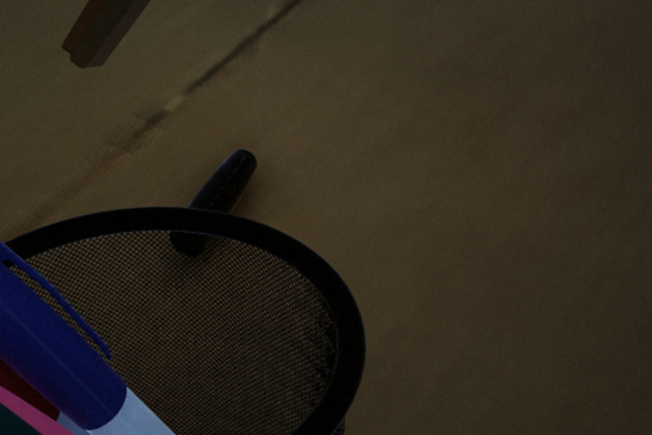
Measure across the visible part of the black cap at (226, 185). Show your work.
Actual size ≈ 1.3 cm
Edge pixels: (211, 174), (241, 196)
Apparent size = √((241 − 211)² + (196 − 174)²) = 37 px
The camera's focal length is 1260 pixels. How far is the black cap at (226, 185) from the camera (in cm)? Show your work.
Depth = focal length × actual size ÷ apparent size = 1260 × 1.3 ÷ 37 = 44.3 cm
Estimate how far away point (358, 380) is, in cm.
23.0
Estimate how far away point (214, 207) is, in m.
0.43
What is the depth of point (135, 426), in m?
0.26
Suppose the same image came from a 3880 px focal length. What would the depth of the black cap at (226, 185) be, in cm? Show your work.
Depth = focal length × actual size ÷ apparent size = 3880 × 1.3 ÷ 37 = 136.3 cm
